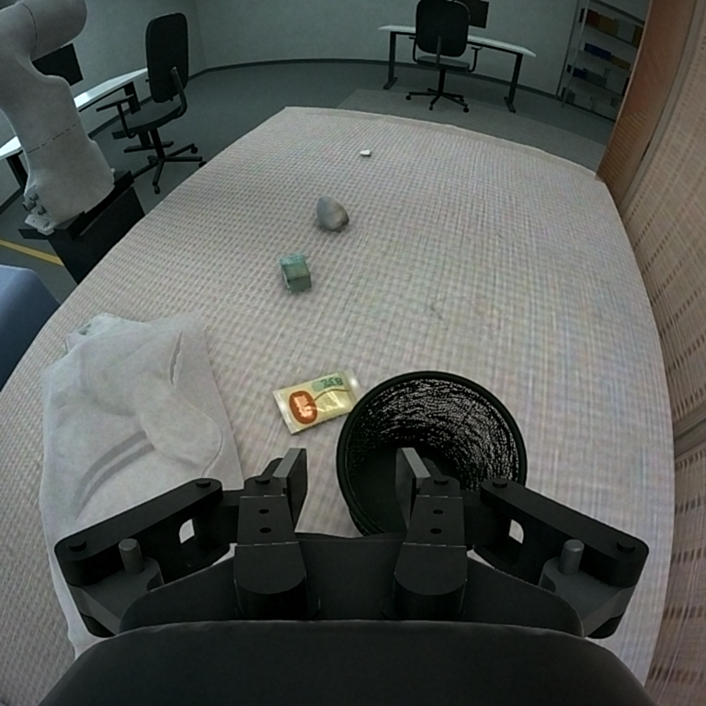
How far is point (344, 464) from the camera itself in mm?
148

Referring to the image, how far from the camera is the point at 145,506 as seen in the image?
0.257 feet

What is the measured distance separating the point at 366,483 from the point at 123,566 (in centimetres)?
18.8

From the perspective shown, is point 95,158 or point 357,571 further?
point 95,158

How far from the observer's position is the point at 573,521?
70 millimetres

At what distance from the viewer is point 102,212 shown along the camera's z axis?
45.7 cm

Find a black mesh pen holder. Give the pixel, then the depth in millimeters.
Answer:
(377,492), 228 millimeters

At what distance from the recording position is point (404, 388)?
17.9cm

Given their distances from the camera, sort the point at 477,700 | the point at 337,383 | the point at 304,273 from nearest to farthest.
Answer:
1. the point at 477,700
2. the point at 337,383
3. the point at 304,273

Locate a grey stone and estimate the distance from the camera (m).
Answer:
(329, 214), 0.371 m

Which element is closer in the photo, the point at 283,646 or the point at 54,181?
the point at 283,646

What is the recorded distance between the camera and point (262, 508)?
76 millimetres

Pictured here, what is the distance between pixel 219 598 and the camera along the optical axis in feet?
0.162

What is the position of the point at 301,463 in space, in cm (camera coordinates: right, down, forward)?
(-2.0, 4.4, 13.6)

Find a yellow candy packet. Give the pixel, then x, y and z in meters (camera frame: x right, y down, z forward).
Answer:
(301, 399), at (-0.039, 0.035, 0.262)

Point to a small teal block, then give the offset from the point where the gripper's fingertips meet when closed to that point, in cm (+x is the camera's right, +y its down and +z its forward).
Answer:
(296, 278), offset (-5.2, -12.1, 17.8)

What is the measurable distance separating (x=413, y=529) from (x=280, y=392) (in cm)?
21.5

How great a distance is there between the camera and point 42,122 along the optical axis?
0.286m

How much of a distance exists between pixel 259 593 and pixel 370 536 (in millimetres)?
39

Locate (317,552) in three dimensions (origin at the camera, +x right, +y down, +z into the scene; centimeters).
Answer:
(-0.8, 4.3, 6.8)

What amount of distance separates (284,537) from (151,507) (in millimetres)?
43
